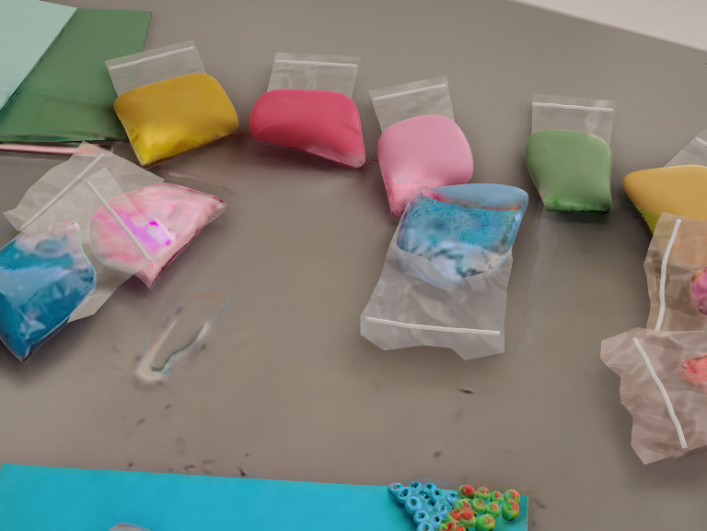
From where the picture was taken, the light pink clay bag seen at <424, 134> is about 64.1 centimeters away.
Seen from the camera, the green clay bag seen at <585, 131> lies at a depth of 65.2 centimeters.
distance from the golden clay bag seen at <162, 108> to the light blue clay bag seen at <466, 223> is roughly 16.5 centimeters
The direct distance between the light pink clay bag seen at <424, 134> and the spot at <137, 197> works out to 13.8 centimeters.
